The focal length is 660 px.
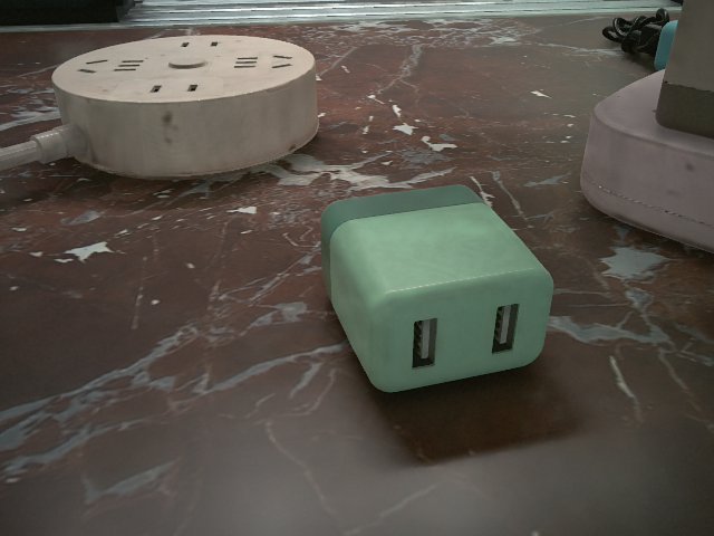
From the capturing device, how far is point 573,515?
0.375 feet

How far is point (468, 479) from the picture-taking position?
0.121 m

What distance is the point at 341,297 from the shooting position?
0.148 meters

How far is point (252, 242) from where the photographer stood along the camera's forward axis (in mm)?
197

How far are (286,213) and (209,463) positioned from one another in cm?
10.4

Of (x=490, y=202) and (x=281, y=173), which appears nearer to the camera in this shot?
(x=490, y=202)

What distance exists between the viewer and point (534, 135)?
271mm

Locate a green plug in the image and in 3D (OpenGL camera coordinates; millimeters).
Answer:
(422, 283), at (13, -3, -129)

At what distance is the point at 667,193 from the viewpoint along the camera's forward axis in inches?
7.34

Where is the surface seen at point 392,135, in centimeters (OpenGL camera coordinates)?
(1.5, 5.5, -27.2)

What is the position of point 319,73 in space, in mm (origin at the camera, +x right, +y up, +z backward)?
(-20, 105, -353)

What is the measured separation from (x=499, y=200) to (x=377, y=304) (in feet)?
0.352

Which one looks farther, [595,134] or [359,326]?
[595,134]

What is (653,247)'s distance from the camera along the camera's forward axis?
193 millimetres

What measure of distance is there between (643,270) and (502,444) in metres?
0.081

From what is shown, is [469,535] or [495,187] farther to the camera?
[495,187]

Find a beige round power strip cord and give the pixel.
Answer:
(23, 150)

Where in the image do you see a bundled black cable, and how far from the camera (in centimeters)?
[633,40], 37.1 centimeters

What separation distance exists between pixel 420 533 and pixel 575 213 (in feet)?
0.433

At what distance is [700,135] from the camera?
182mm
